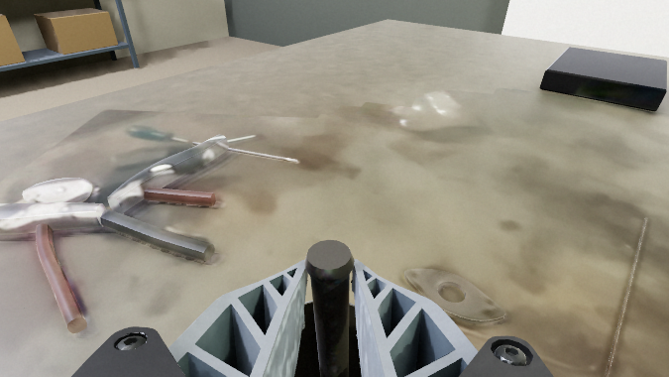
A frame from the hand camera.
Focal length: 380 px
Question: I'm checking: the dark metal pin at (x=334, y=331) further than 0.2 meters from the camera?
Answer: No

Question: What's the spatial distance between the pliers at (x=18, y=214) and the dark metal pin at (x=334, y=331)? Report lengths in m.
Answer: 0.384 meters

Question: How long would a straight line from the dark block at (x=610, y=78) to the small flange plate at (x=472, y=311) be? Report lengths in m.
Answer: 0.637 meters

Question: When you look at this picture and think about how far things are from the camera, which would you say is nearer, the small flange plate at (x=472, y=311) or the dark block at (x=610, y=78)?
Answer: The small flange plate

